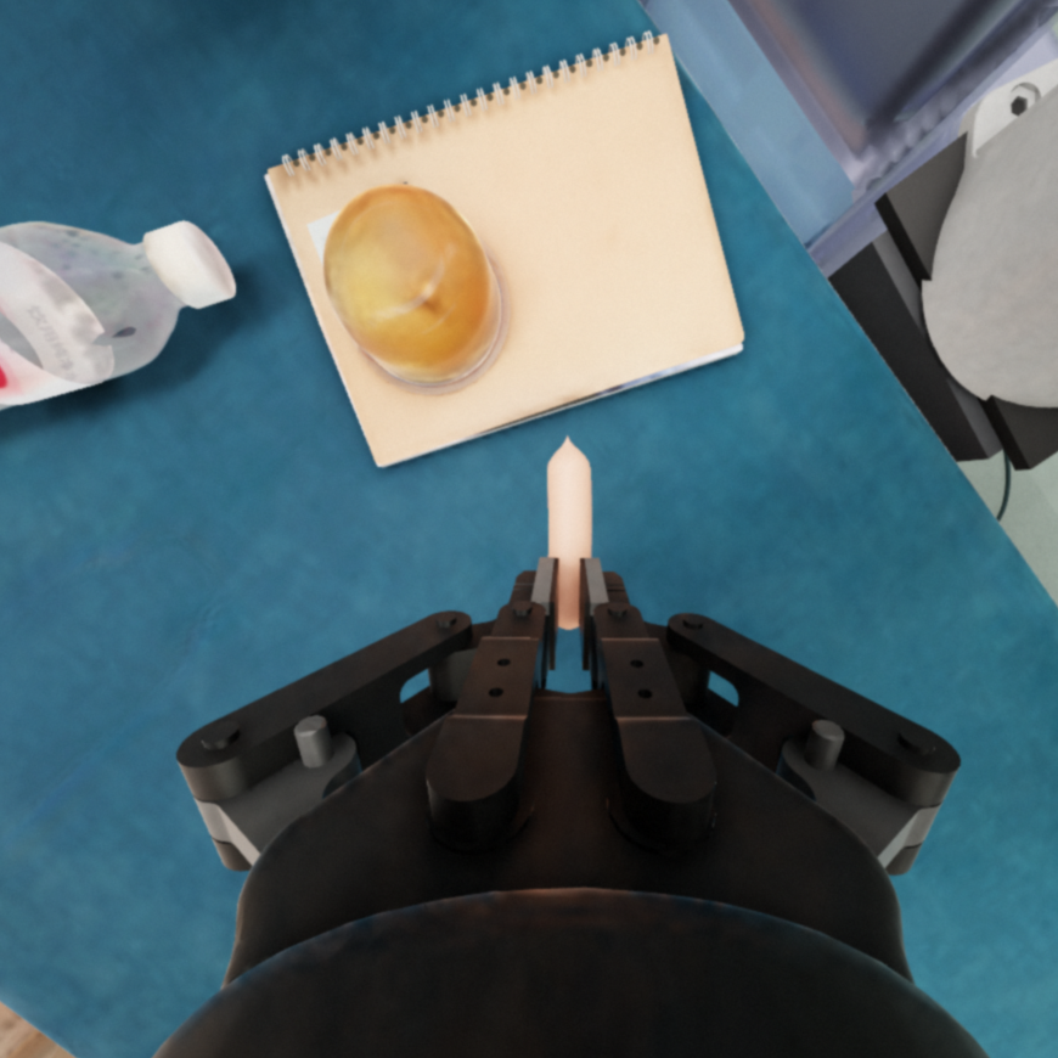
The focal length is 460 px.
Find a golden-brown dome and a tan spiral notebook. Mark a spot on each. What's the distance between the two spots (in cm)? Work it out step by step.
Golden-brown dome: pixel (395, 314), depth ≈ 19.6 cm
Tan spiral notebook: pixel (596, 195), depth ≈ 23.2 cm
Offset across the image ≈ 12.0 cm
Depth offset = 23.2 - 19.6 = 3.6 cm
Total distance = √(offset across the image² + depth offset²) = √(12.0² + 3.6²) = 12.5 cm
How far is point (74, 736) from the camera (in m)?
0.287
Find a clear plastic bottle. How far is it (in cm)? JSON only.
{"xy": [99, 328], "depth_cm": 20.4}
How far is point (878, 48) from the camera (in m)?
0.309
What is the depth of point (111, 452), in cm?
25.8
